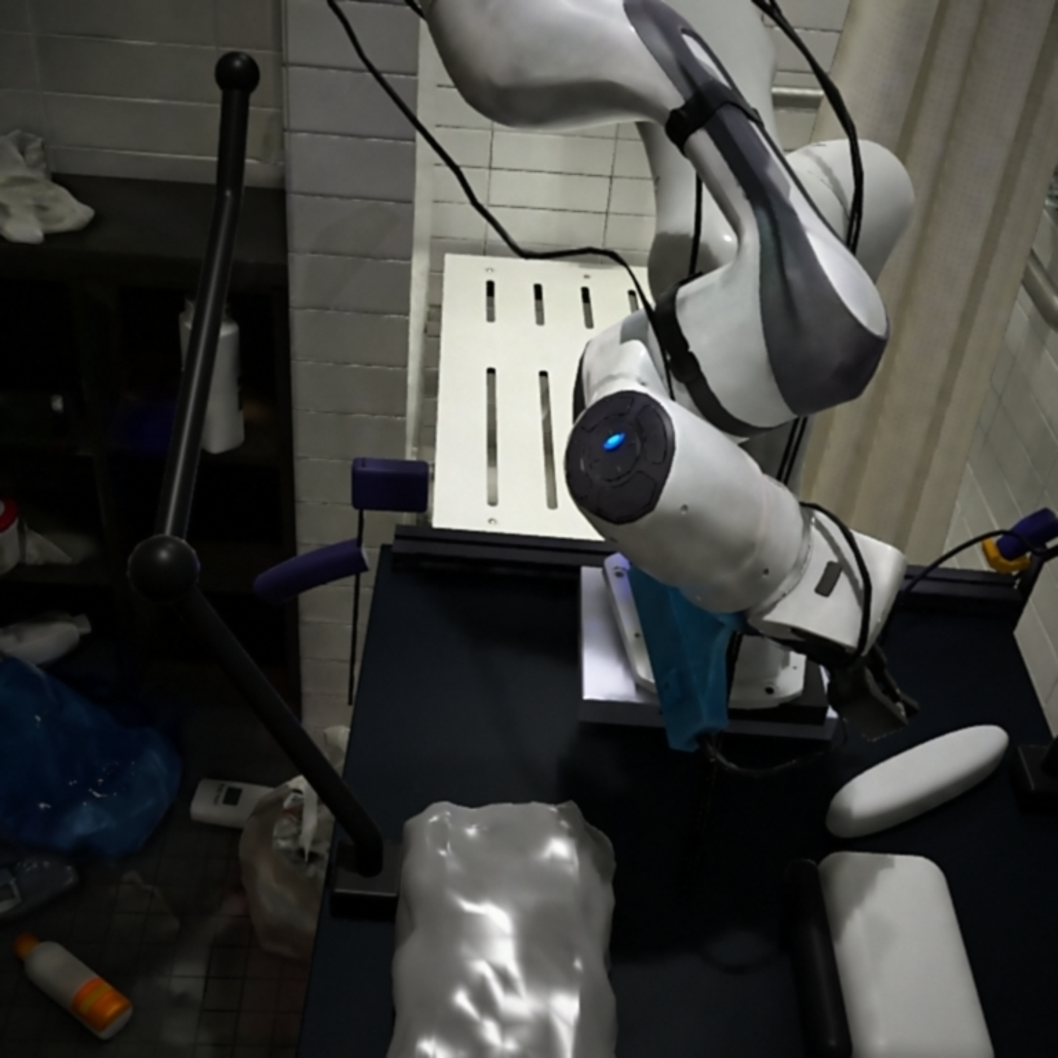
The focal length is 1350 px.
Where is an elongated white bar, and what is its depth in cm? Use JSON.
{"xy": [962, 766], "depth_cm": 106.1}
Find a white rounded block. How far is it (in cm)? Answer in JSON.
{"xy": [876, 998], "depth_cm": 87.6}
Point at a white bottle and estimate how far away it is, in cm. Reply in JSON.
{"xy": [81, 1000], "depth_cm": 179.9}
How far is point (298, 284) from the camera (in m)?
1.625
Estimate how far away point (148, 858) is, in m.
2.044
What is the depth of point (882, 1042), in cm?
85.2
